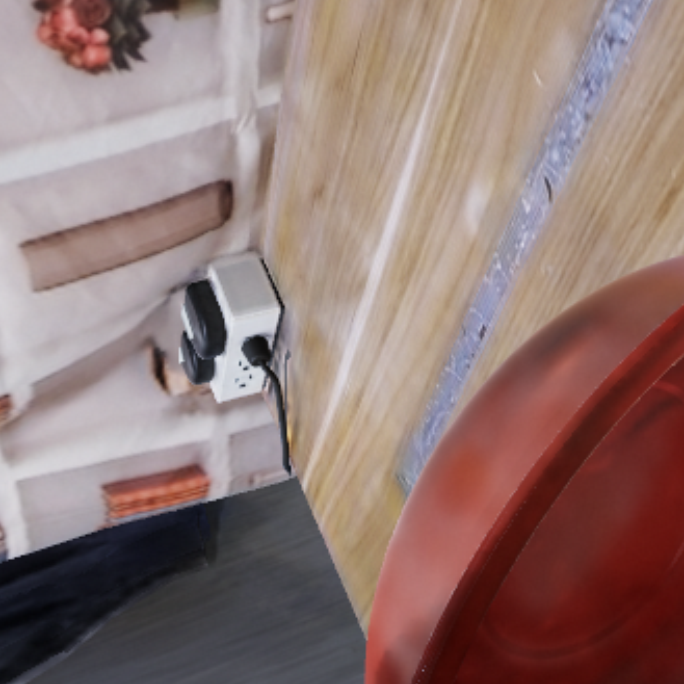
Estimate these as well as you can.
Question: how far away is the spot at (x=314, y=610) from the spot at (x=177, y=680)
Use m.
Answer: 0.29 meters

Question: what's the real distance the spot at (x=231, y=312) to the spot at (x=19, y=678)
Use m.
Answer: 1.34 meters

Question: I need the actual distance from the white power socket box at (x=238, y=308) to the spot at (x=181, y=610), not the on-screen one. Use m.
Answer: 1.36 meters

Question: Say the depth of the spot at (x=333, y=641). Use m.
Answer: 2.07 meters

Question: Depth estimate for the white power socket box at (x=238, y=308), please. Use m.
Answer: 0.83 meters

Question: What's the distance to the spot at (x=19, y=678) from the camera position? Use m.
Answer: 1.91 meters

Question: What distance is there between the spot at (x=333, y=641) and the spot at (x=512, y=439)? Use m.
Answer: 2.01 meters

